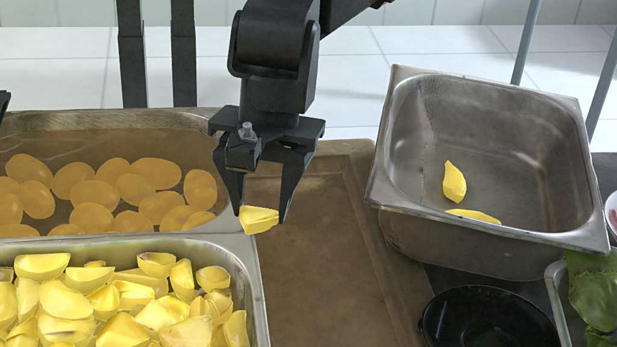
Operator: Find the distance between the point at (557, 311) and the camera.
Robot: From the lens, the point at (557, 311) is about 78.9 centimetres away.
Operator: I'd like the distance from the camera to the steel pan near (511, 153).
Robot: The steel pan near (511, 153) has a depth from the camera of 110.0 centimetres.
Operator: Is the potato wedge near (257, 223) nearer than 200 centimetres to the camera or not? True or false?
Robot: True
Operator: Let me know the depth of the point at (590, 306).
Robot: The distance from the camera to the point at (590, 306) is 82.0 centimetres.
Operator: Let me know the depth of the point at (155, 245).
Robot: Relative to the camera, the point at (155, 245) sits at a depth of 78.3 centimetres.
